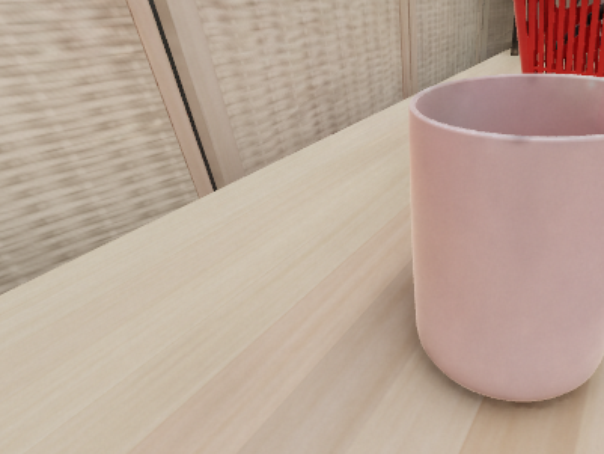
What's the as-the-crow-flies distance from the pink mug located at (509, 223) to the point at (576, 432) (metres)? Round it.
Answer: 0.09 m.
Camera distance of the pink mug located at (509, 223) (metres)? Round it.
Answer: 0.09 m.
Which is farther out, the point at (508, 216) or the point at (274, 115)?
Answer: The point at (274, 115).
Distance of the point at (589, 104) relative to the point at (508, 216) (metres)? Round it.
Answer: 0.08 m.
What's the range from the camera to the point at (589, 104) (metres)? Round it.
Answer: 0.12 m.
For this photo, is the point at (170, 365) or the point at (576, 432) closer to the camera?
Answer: The point at (576, 432).
